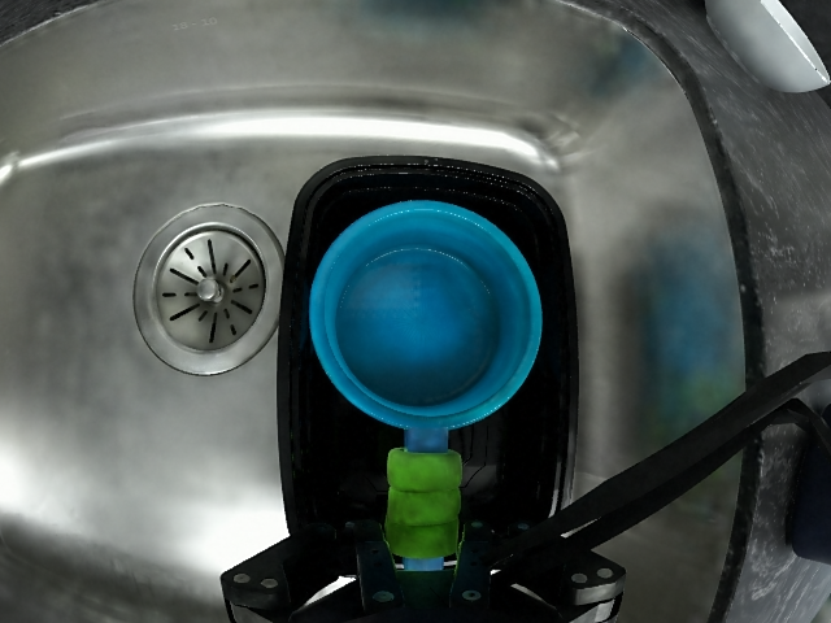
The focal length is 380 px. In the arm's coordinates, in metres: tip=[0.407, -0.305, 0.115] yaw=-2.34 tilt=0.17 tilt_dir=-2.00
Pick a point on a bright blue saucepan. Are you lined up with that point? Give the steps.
Bright blue saucepan: at (427, 300)
Where the gripper would land: (412, 493)
Offset right in the picture: about 0.008 m
Offset up in the picture: about 0.120 m
Picture right, in the arm's axes = (cos(yaw), sin(yaw)) = (cos(-2.34), sin(-2.34)) = (-0.696, -0.718)
Picture up, in the arm's axes = (-sin(yaw), cos(yaw)) = (0.718, -0.696)
Move = offset right * picture right + offset up * picture up = 0.008 * (-0.696, -0.718) + 0.120 * (0.718, -0.696) = (0.081, -0.089) m
Target = tip + move = (0.407, -0.305) + (0.081, -0.089) = (0.488, -0.394) m
Distance to move = sqrt(0.081^2 + (-0.089)^2) = 0.120 m
Lined up (within 0.02 m)? 0.120 >= 0.02, so no
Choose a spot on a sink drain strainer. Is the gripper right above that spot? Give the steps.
Sink drain strainer: at (194, 277)
Where the gripper would land: (412, 493)
Offset right in the picture: about -0.155 m
Offset up in the picture: about 0.140 m
Picture right, in the arm's axes = (cos(yaw), sin(yaw)) = (cos(-2.34), sin(-2.34)) = (-0.696, -0.718)
Picture up, in the arm's axes = (-sin(yaw), cos(yaw)) = (0.718, -0.696)
Move = offset right * picture right + offset up * picture up = -0.155 * (-0.696, -0.718) + 0.140 * (0.718, -0.696) = (0.208, 0.014) m
Target = tip + move = (0.407, -0.305) + (0.208, 0.014) = (0.615, -0.291) m
Distance to move = sqrt(0.208^2 + 0.014^2) = 0.208 m
Lined up (within 0.02 m)? 0.208 >= 0.02, so no
